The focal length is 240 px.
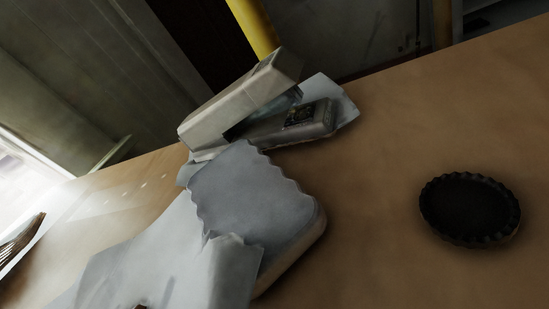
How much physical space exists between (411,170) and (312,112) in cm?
8.4

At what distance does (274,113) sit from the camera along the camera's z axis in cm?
18.1

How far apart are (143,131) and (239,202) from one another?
0.660m

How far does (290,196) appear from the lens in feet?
0.403

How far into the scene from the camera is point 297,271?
0.111 metres

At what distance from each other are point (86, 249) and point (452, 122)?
0.990 feet

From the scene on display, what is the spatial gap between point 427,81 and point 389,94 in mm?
26

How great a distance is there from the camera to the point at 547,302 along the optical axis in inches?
2.52

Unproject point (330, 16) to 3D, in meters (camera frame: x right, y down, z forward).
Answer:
(0.380, -0.924, 1.523)

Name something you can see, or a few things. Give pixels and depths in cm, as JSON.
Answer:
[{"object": "black disc", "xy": [456, 209], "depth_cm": 8.9}, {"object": "napkin", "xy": [345, 113], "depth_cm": 16.8}]

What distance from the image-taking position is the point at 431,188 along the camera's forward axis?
0.326 feet

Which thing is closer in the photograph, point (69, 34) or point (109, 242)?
point (109, 242)

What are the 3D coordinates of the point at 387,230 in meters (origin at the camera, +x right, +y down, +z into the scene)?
(0.051, 0.034, 0.102)

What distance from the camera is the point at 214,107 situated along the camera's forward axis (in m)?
0.183

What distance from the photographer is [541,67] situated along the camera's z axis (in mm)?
118

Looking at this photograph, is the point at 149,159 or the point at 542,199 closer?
the point at 542,199

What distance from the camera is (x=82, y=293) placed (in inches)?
6.91

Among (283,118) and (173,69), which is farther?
(173,69)
